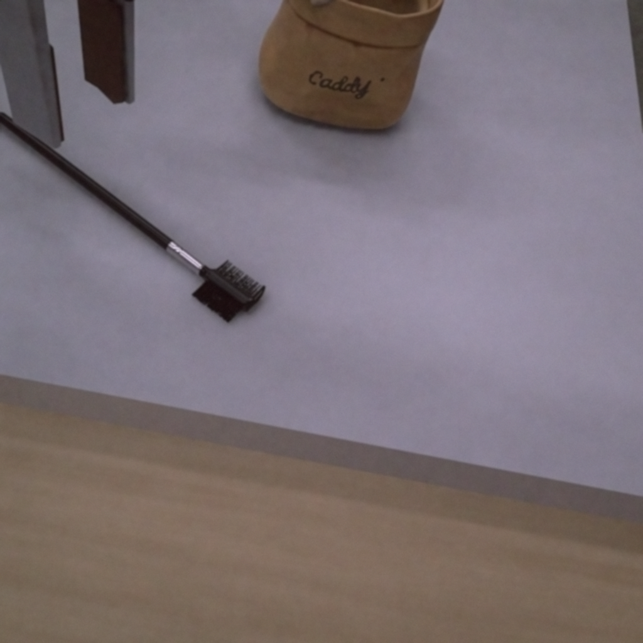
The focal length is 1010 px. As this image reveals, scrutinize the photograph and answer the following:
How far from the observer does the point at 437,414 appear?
436 millimetres

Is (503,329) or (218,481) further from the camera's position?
(503,329)

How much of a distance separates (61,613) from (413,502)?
0.150 meters

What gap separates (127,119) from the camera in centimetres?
51.1

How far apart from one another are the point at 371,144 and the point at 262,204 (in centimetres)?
7.7

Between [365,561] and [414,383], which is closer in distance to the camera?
[365,561]

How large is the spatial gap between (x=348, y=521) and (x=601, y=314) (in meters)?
0.166

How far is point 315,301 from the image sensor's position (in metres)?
0.462

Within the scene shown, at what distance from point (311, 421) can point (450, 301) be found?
99 millimetres

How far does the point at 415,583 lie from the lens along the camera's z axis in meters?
0.411

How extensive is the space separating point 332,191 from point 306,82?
0.056m

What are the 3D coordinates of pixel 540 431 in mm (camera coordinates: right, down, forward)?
(95, 48, 441)

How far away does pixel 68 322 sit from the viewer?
0.430 m

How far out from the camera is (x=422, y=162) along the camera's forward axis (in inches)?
20.93

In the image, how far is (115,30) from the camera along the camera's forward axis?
42.7 cm

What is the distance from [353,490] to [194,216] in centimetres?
15.0

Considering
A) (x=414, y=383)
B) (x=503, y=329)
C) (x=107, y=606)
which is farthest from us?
(x=503, y=329)

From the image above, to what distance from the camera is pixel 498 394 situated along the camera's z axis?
0.449 m

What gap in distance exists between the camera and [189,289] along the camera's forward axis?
0.453 metres

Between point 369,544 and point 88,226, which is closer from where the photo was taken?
point 369,544

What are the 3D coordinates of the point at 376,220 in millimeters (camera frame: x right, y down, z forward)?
(27, -50, 500)

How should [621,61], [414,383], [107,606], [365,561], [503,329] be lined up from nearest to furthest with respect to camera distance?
1. [107,606]
2. [365,561]
3. [414,383]
4. [503,329]
5. [621,61]

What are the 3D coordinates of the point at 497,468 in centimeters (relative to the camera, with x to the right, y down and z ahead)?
(7.3, 6.2, 42.5)
